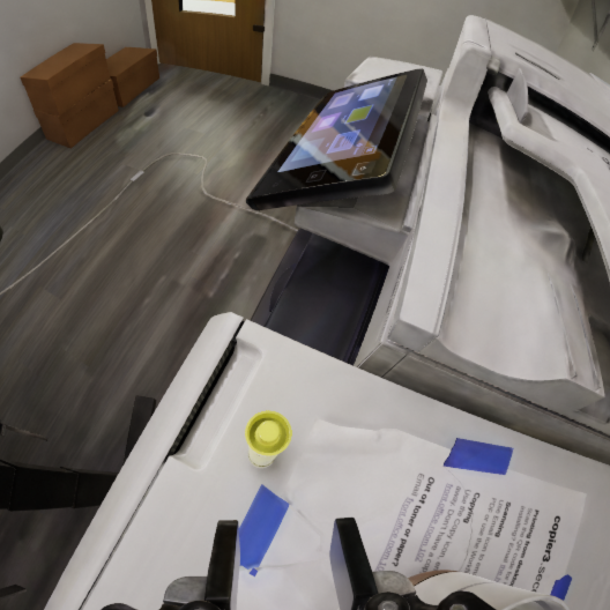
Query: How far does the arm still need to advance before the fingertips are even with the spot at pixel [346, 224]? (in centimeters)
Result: 28.8 cm
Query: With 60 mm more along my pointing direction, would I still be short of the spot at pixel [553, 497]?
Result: yes
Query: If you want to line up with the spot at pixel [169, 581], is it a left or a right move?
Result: left
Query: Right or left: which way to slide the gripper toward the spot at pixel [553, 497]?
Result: right
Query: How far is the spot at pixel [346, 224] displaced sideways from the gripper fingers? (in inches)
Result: right by 3.2 in
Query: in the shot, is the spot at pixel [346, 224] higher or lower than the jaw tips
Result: higher
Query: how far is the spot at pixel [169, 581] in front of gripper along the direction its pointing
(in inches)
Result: 2.4 in
